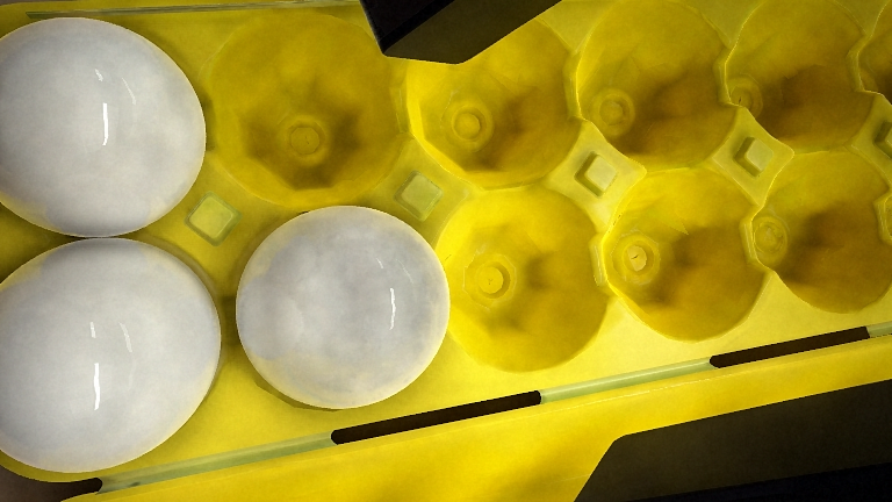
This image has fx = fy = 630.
The real width of the egg located at (335, 317) is roughly 1.8 inches.
